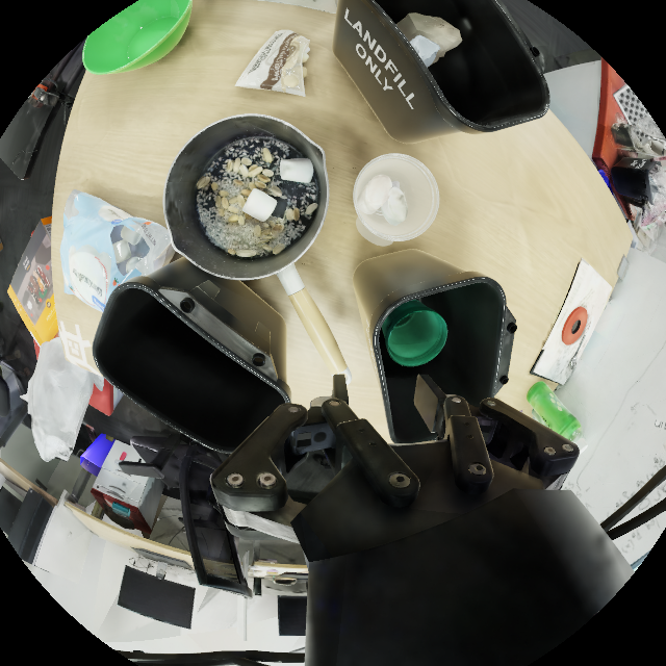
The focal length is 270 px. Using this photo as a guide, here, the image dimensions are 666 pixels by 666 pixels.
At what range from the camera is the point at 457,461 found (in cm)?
7.2

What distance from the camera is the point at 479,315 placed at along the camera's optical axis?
0.794 feet

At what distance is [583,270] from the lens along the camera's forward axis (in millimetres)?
357

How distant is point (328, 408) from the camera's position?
0.114 meters

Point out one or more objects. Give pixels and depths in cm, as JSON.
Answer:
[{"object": "marshmallow", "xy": [258, 205], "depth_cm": 25.7}, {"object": "white bag", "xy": [57, 388], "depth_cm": 37.3}, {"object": "white saucepan", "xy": [185, 212], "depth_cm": 24.8}]

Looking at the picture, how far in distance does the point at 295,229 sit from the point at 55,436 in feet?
2.427

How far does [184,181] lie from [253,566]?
193.8cm

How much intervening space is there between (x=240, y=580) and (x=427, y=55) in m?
1.619

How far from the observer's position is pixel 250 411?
0.964 ft

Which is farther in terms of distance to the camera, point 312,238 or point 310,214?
point 310,214

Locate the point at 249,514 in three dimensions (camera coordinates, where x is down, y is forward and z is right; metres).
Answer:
(0.054, 0.064, -0.025)

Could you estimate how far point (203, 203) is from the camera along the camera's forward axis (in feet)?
0.879

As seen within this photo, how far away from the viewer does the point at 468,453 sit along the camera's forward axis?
7.3 centimetres

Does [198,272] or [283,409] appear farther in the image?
[198,272]

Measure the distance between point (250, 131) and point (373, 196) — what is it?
0.512ft

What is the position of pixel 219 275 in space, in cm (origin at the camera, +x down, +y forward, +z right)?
(-5.7, 24.4, -11.3)

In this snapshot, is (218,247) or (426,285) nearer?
(426,285)

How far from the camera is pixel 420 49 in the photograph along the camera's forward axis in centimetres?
12.5
